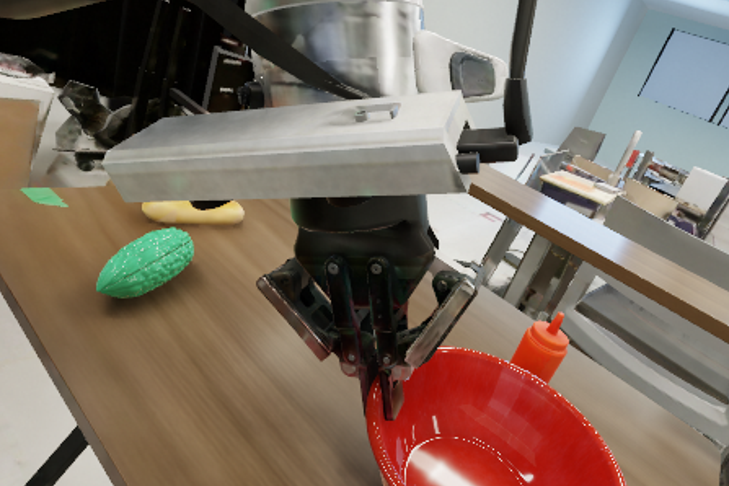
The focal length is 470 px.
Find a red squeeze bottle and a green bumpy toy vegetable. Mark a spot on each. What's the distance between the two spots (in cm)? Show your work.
Red squeeze bottle: at (543, 354), depth ≈ 36.0 cm
Green bumpy toy vegetable: at (124, 274), depth ≈ 34.7 cm
Gap across the image ≈ 32.2 cm
Depth gap = 36.0 - 34.7 = 1.3 cm
Total distance = sqrt(gap across the image^2 + depth gap^2) = sqrt(32.2^2 + 1.3^2) = 32.2 cm
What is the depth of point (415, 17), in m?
0.22
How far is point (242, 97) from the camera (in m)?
0.22
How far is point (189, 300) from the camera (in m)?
0.39
